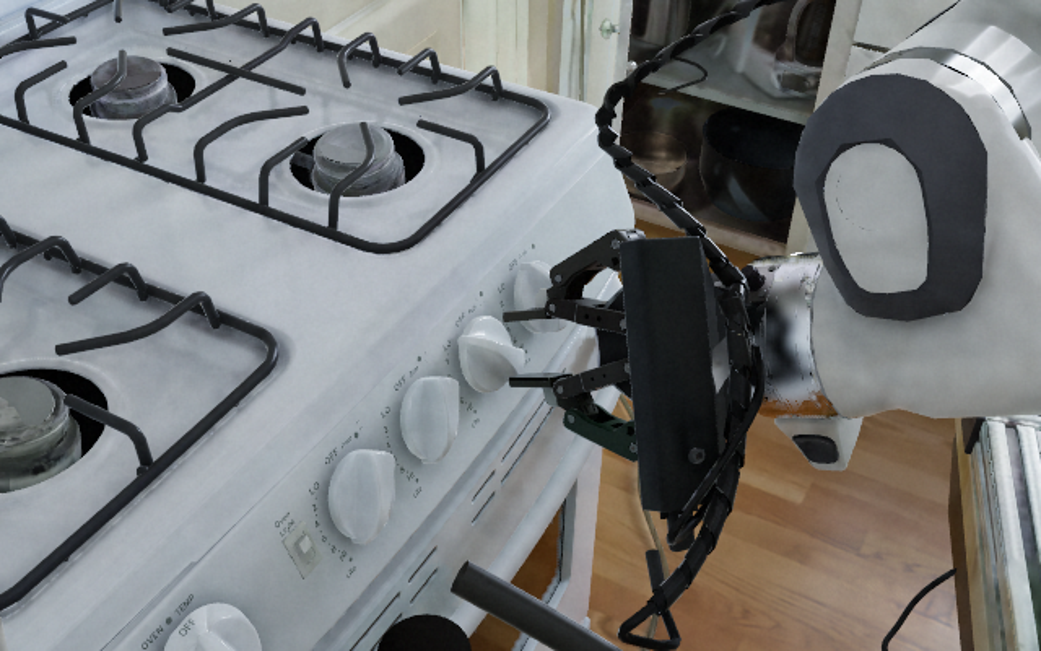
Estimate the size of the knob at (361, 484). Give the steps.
Physical span: about 5.3 cm
Opposite edges: (361, 449), (361, 543)
Apparent span = 543 - 449 = 94 px
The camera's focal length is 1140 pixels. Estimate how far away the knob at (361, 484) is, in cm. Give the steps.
Depth = focal length * physical span / apparent span = 1140 * 5.3 / 94 = 64.3 cm
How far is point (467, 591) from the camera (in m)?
0.142
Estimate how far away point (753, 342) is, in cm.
57.6
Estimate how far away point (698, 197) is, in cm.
244.3
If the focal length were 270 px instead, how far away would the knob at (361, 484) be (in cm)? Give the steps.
Depth = focal length * physical span / apparent span = 270 * 5.3 / 94 = 15.2 cm
